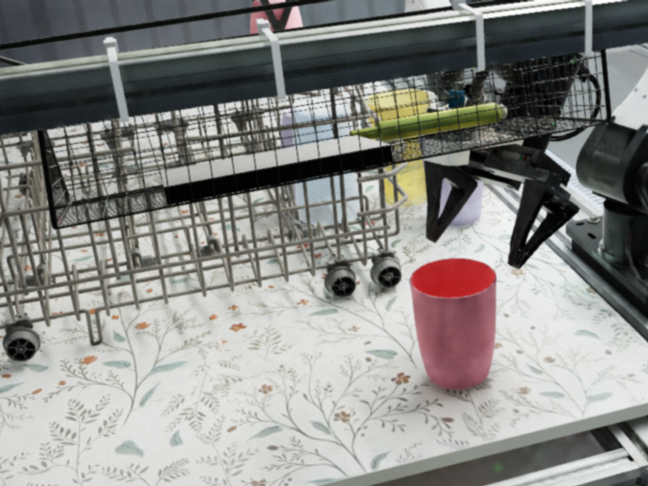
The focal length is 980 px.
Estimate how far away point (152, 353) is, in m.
0.991
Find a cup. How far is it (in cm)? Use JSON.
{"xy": [463, 352], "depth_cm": 87.2}
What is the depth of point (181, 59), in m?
0.539
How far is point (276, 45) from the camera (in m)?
0.550
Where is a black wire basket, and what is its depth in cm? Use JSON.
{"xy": [54, 172], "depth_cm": 64.0}
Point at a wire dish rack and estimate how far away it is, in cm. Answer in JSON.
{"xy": [383, 274], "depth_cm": 107.6}
